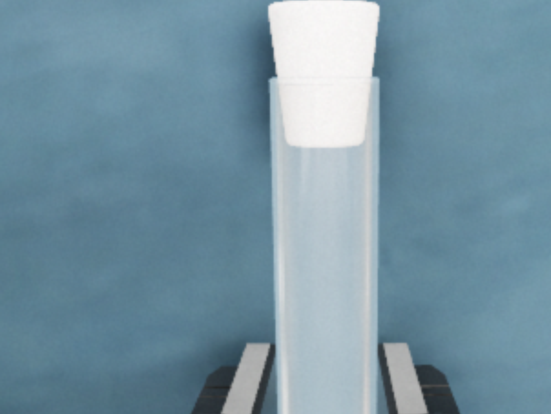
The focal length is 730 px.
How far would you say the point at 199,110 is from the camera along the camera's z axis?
0.156m

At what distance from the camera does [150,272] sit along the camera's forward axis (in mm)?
163

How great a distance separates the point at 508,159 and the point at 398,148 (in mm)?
23

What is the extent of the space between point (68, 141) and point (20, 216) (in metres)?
0.020

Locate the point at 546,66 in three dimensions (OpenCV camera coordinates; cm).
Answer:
(5.6, -2.9, 14.8)

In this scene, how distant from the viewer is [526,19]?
14.6 cm

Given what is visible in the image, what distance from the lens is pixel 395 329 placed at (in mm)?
161

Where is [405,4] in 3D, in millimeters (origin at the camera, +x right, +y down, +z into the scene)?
(27, -41, 148)

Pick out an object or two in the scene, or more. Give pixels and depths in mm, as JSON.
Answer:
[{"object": "white stopper", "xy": [298, 33], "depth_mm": 131}, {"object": "clear test tube", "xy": [338, 154], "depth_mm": 132}]

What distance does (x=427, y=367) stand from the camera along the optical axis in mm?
148

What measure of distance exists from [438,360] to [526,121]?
56mm

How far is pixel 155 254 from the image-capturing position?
16.2 cm

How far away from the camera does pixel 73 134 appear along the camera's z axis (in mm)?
159

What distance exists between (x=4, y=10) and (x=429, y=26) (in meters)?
0.087

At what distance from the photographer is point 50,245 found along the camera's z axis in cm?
16.4
